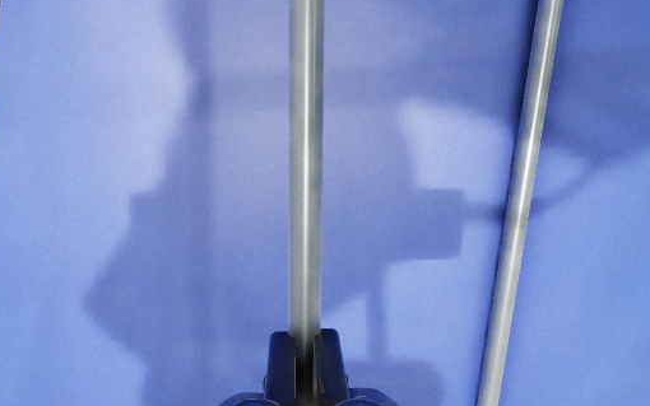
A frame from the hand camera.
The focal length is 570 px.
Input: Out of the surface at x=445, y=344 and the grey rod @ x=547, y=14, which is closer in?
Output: grey rod @ x=547, y=14
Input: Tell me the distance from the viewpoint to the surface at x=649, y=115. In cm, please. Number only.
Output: 23.5
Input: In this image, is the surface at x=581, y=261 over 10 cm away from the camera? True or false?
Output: True
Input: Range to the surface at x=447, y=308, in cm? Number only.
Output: 25.2
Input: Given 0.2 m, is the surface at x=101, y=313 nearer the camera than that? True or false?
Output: False
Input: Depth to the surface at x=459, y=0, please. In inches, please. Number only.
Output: 8.6
